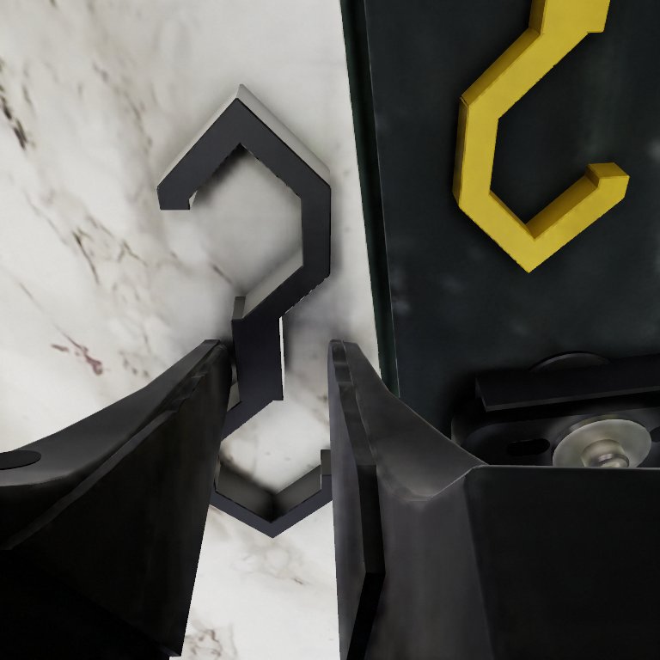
Query: Determine the left-right offset of the yellow hook at (x=545, y=23) from the fingertips.
(A) 0.049m to the right (B) 0.049m to the left
Result: A
Query: Need the left-right offset of the spot at pixel (x=207, y=213) wrt the fingertips.
Result: 0.015m to the left
Query: distance gripper fingertips→the spot at pixel (x=658, y=294)?
(A) 0.093m (B) 0.044m
Result: A
Query: Distance of the spot at pixel (x=314, y=298) from the gripper fingertips?
Result: 0.012m
Query: What is the projected distance from the fingertips to the yellow hook at (x=545, y=23) along the approach direction?
Result: 0.020m
